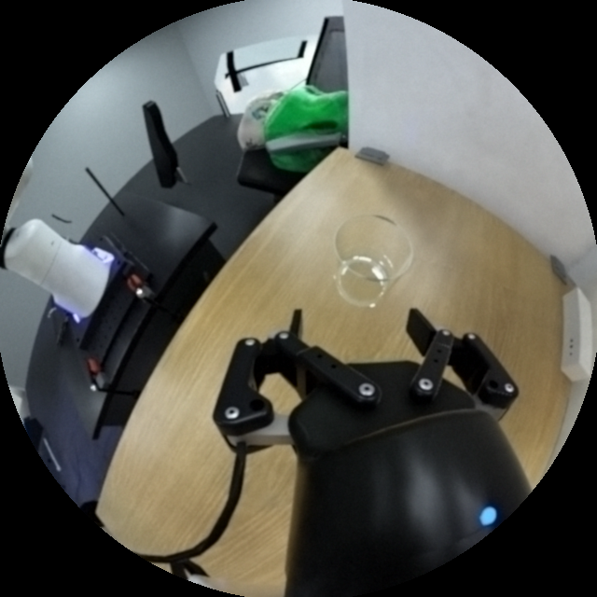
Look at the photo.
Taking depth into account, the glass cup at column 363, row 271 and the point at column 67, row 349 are 78.3 cm apart.
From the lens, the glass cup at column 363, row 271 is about 26.9 cm away.
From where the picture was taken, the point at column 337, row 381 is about 7.6 cm away.
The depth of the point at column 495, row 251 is 25.9 cm.
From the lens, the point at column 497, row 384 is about 6.0 cm away.
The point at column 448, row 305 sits 24.1 cm from the camera.
